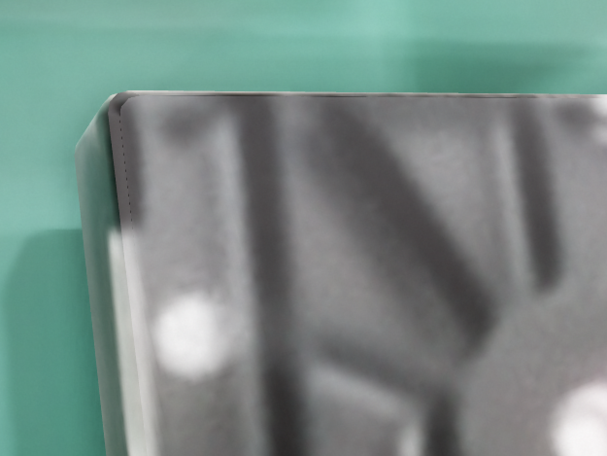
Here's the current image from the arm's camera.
Operator: Find the distance between the spot at [68, 97] and the camera. Give it in inches.
Robot: 6.1
Operator: Distance of the spot at [523, 368] from camera < 3.4 inches?
Robot: no
Operator: Estimate the camera's range to the spot at [276, 17]. Give it in inches.
Robot: 6.7
Operator: Estimate how far from the lens the spot at [84, 292] is. Give it in inches.
Robot: 5.9
